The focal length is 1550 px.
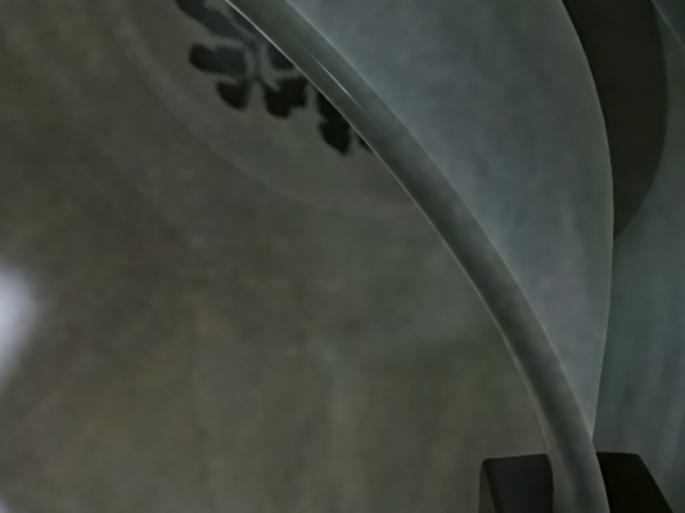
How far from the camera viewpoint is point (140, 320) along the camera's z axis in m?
0.240

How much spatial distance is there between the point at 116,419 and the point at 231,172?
0.042 meters

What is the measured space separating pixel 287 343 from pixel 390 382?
2.0cm

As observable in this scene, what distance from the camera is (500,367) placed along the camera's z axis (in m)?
0.206

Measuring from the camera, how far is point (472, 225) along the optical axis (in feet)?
0.391

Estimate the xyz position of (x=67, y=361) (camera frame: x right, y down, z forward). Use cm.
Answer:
(-4.2, 1.6, 23.8)

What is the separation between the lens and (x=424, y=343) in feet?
0.726

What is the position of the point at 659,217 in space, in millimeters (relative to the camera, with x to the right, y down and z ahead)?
(42, -5, 206)

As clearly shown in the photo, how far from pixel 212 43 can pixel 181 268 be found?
39 mm

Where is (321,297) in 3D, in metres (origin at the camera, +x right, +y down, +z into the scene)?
(-0.003, 0.006, 0.234)

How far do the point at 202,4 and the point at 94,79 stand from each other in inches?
1.08

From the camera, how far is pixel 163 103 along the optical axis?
0.234 metres

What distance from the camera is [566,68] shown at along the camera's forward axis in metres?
0.157

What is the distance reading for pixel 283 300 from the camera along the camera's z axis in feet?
0.777

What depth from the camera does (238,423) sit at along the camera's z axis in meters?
0.233

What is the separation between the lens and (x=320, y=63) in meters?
0.114
